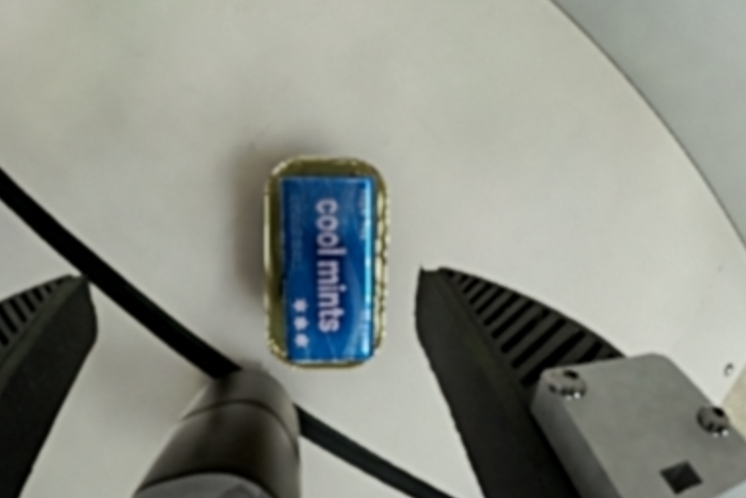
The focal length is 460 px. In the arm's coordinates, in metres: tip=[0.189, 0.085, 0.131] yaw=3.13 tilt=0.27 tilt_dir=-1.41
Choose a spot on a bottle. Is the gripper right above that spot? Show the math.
Bottle: pixel (221, 452)
Going straight down, the gripper lands at: (273, 258)
Gap right in the picture ~ -0.019 m
Gap up in the picture ~ -0.066 m
Picture right, in the arm's axes = (cos(yaw), sin(yaw)) = (cos(3.13), sin(3.13)) = (-1.000, 0.012)
Picture up, in the arm's axes = (-sin(yaw), cos(yaw)) = (-0.012, -1.000)
Move = gap right * picture right + gap up * picture up = -0.019 * (-1.000, 0.012) + (-0.066) * (-0.012, -1.000) = (0.020, 0.066) m
Goal = tip + move = (0.189, 0.085) + (0.020, 0.066) = (0.209, 0.151) m
Distance to move = sqrt(0.020**2 + 0.066**2) = 0.069 m
Lined up (within 0.02 m)? 0.069 >= 0.02, so no
